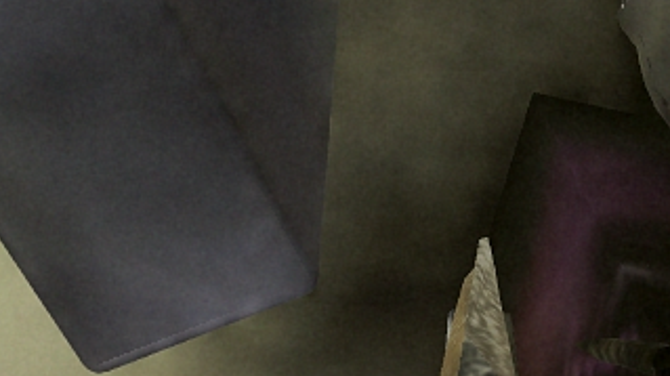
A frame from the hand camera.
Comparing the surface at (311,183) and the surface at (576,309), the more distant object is the surface at (576,309).
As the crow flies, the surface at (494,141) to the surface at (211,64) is 19 cm.
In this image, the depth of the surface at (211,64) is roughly 7 cm.
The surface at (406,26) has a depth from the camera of 24 cm.
